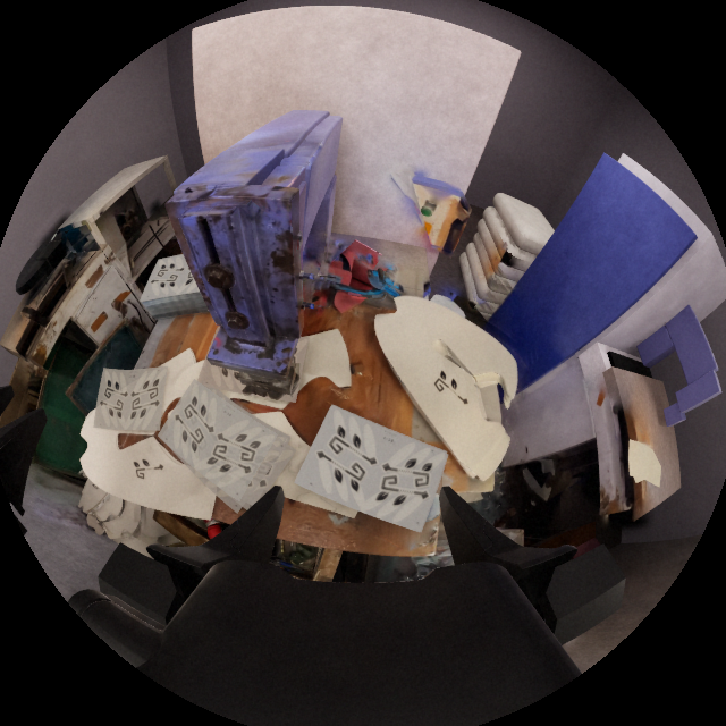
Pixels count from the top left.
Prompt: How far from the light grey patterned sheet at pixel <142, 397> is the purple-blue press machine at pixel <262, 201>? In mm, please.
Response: 480 mm

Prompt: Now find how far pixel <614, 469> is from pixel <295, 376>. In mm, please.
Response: 1156 mm

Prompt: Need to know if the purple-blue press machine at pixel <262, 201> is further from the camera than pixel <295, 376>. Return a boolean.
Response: False

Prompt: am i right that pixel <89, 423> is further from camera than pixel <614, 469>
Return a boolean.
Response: False

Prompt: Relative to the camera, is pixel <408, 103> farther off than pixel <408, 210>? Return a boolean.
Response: False

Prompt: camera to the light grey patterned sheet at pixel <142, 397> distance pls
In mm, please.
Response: 400 mm

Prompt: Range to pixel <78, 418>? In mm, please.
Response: 803 mm

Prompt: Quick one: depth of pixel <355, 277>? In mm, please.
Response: 542 mm

